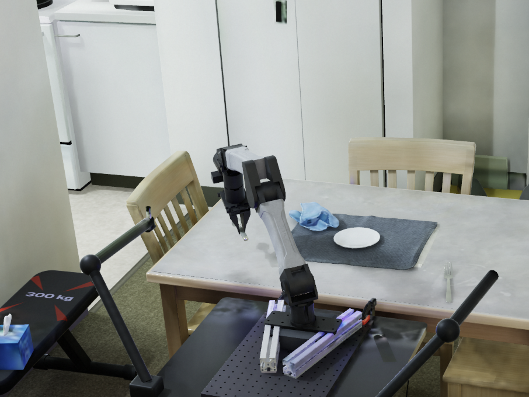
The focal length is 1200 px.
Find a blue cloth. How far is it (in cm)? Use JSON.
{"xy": [312, 216], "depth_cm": 371.5}
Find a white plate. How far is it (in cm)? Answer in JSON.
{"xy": [357, 239], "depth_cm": 361.4}
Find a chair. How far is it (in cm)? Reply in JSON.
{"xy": [498, 375], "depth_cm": 349.7}
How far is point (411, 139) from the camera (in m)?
4.002
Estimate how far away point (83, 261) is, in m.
3.069
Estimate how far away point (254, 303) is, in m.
3.384
